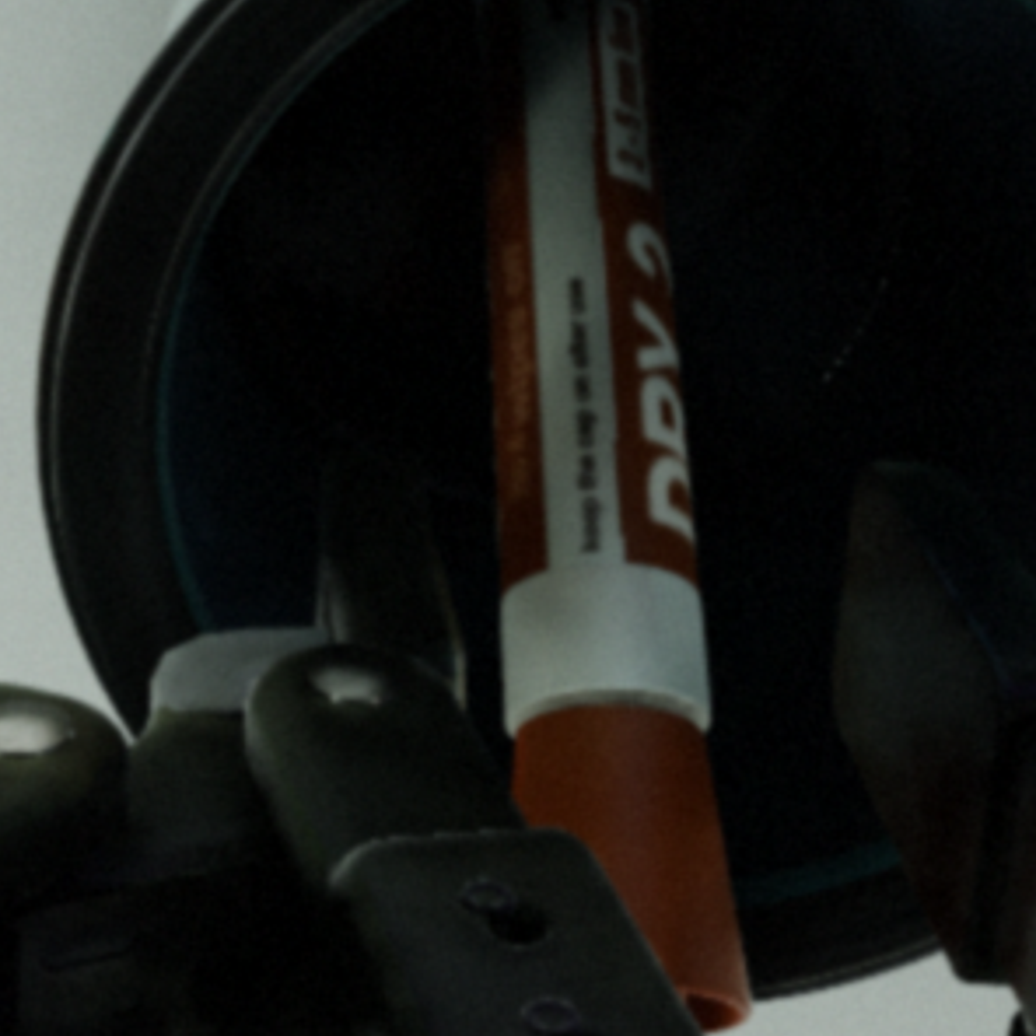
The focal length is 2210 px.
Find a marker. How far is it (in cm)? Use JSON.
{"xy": [558, 474], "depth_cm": 18.9}
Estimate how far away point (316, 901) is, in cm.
10.8
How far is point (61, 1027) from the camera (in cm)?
11.8
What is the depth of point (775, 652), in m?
0.220
